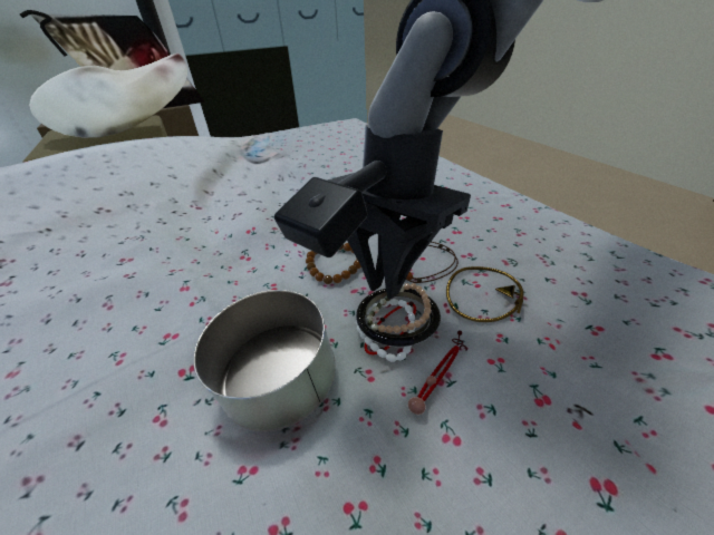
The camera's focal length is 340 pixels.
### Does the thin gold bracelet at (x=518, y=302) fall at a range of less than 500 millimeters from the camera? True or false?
True

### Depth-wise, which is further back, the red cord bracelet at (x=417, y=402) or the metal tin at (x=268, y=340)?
metal tin

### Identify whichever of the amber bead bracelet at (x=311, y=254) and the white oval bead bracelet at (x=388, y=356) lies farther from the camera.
amber bead bracelet

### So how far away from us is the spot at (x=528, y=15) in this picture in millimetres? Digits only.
181

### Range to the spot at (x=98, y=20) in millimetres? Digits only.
893

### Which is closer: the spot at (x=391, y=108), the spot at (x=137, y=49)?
spot at (x=391, y=108)

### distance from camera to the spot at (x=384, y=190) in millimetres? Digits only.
249

